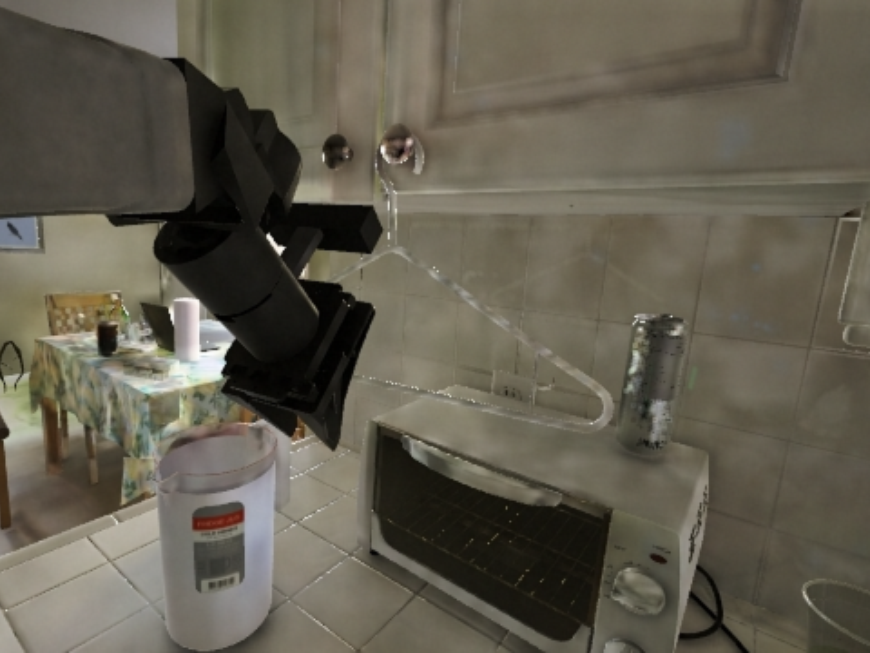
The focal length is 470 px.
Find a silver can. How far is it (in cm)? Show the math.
Position in the image: (669, 341)
Opposite edges: (640, 454), (662, 313)
Apparent span = sqrt((662 - 640)^2 + (454 - 313)^2) = 143 px
Physical span: about 16.6 cm
Depth = focal length * physical span / apparent span = 470 * 16.6 / 143 = 54.6 cm
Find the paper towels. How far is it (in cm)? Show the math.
Position in the image: (183, 312)
Opposite edges: (186, 297), (186, 362)
Apparent span = 362 - 297 = 65 px
Physical span: about 29.7 cm
Depth = focal length * physical span / apparent span = 470 * 29.7 / 65 = 214.8 cm
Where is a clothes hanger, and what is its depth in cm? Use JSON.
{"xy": [454, 401], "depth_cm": 44.2}
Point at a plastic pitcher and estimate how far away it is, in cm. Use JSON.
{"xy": [205, 555], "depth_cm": 46.6}
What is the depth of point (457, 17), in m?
0.413
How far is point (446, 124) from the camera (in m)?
0.431
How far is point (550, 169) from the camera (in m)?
0.376
